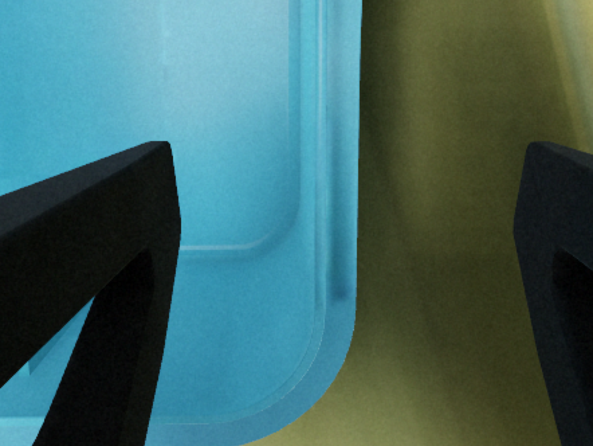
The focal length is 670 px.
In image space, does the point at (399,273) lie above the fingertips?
No.
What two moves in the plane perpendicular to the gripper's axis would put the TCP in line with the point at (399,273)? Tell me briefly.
Translate 17 mm to the right and 68 mm down.
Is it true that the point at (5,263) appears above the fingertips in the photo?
No.
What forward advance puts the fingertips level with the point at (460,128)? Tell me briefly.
Around 73 mm forward.
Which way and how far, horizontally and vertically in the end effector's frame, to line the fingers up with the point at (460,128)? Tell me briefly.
You'd move 31 mm to the right and 32 mm down.
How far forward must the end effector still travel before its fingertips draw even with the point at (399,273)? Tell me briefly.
That'd be 60 mm.
